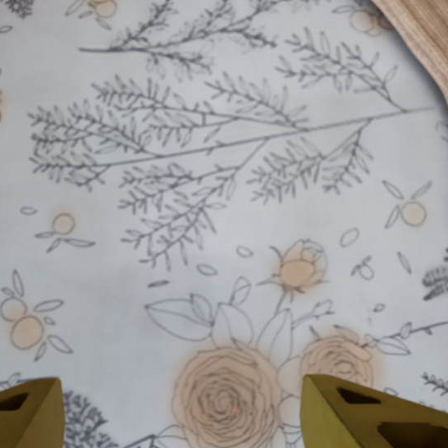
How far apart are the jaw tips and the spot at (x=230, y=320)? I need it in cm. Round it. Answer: The separation between the fingertips and the spot at (x=230, y=320) measures 8 cm.
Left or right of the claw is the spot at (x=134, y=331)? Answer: Relative to the gripper, the spot at (x=134, y=331) is on the left.
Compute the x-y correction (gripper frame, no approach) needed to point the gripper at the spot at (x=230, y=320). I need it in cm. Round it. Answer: The alignment correction needed for the spot at (x=230, y=320) in the gripper's frame is 2 cm to the right and 4 cm down.
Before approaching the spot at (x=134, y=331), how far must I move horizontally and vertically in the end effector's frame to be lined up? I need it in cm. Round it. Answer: Aligning the claw with the spot at (x=134, y=331) in the gripper's own frame takes 1 cm to the left and 4 cm down.
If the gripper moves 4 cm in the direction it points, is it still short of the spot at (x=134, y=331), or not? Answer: yes
